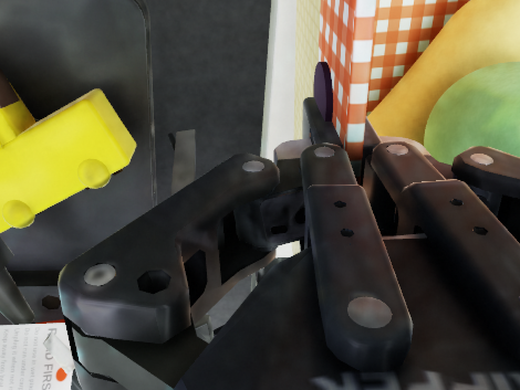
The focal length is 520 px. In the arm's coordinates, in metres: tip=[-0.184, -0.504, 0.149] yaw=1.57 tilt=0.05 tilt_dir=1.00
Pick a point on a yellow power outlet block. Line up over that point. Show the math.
Yellow power outlet block: pixel (0, 138)
Spot straight below the gripper: (286, 42)
Offset right in the image ≈ -0.127 m
Offset up in the image ≈ -0.017 m
Image right, in the arm's axes = (cos(yaw), sin(yaw)) = (cos(1.57), sin(1.57)) = (0.001, 1.000)
Image up, in the arm's axes = (-sin(yaw), cos(yaw)) = (-1.000, 0.001)
Move = offset right × image right + offset up × image up = -0.127 × (0.001, 1.000) + (-0.017) × (-1.000, 0.001) = (0.017, -0.127) m
New position = tip + move = (-0.184, -0.504) + (0.017, -0.127) = (-0.167, -0.631) m
Length of the move = √(0.017² + (-0.127)²) = 0.128 m
Lined up to begin with (within 0.02 m)? 0.128 ≥ 0.02, so no
